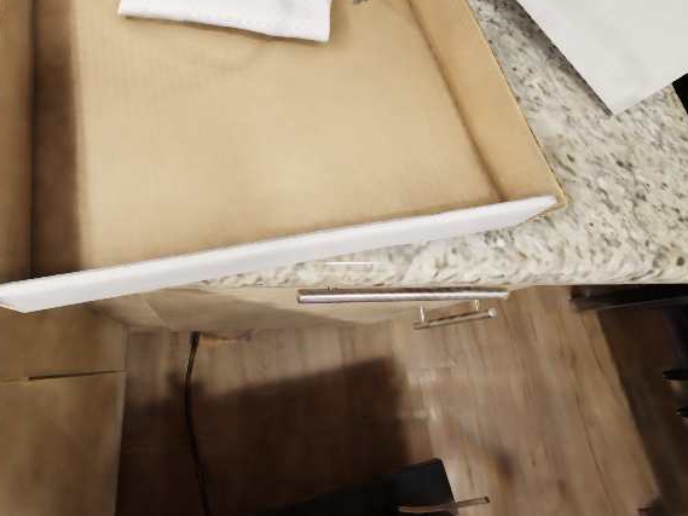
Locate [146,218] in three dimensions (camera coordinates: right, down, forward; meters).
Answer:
(-0.123, -0.025, 0.215)

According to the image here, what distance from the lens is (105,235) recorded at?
0.204 meters

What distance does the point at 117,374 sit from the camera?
2.417 feet

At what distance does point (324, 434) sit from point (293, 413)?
91mm

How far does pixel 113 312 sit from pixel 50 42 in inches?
19.15

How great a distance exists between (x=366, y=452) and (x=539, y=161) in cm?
97.7

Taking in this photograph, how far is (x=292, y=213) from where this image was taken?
250mm

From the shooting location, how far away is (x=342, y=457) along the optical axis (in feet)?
3.502

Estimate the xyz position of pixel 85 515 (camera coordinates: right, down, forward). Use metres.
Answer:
(-0.390, 0.375, 0.557)

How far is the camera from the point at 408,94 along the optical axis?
1.017ft

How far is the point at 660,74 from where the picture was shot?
13.32 inches

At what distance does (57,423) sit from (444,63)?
1.813 ft

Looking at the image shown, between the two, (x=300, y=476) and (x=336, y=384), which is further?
(x=336, y=384)

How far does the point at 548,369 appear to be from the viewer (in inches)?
52.76

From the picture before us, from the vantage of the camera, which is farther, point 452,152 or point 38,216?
point 452,152

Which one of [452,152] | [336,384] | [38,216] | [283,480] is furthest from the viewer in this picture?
[336,384]

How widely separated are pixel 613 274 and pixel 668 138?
0.150 metres

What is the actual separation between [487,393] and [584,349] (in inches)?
14.05

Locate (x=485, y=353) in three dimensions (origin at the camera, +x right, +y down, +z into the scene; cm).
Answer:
(35.9, 25.0, 128.3)

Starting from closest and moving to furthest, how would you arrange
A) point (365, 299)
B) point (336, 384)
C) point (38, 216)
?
point (38, 216) → point (365, 299) → point (336, 384)

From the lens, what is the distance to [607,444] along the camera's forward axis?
1340mm

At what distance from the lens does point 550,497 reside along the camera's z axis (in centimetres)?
123.9

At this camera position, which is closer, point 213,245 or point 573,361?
point 213,245
